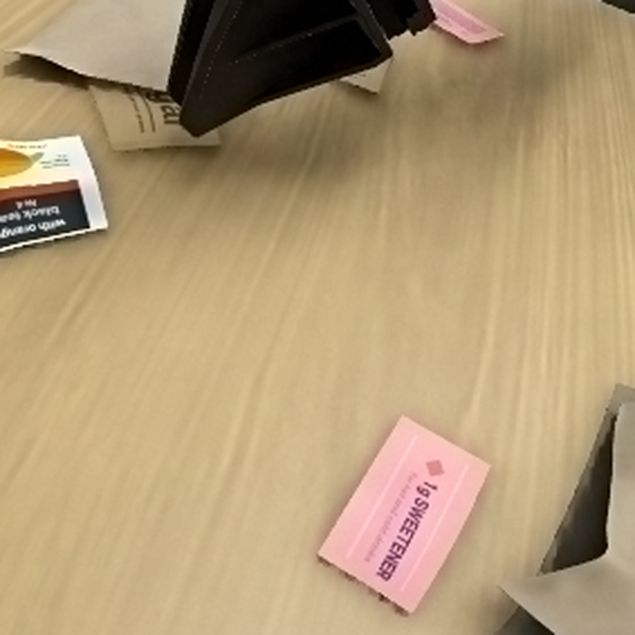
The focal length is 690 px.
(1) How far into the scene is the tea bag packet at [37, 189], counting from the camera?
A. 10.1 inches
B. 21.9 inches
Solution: A. 10.1 inches
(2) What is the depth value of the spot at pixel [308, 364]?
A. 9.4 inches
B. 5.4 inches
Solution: A. 9.4 inches
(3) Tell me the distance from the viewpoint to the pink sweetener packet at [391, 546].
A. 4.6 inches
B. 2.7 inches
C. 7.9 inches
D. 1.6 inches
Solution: C. 7.9 inches
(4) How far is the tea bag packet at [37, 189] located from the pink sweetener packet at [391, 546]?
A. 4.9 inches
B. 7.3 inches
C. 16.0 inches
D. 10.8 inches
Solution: B. 7.3 inches
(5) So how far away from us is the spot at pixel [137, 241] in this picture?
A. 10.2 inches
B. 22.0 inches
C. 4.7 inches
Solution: A. 10.2 inches
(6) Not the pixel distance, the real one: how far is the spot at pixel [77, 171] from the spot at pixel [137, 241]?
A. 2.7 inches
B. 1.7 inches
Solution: B. 1.7 inches
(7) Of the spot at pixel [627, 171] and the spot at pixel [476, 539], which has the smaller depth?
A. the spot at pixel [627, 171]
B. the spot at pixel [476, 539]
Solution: B. the spot at pixel [476, 539]
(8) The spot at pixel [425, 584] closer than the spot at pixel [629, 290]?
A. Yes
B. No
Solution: A. Yes
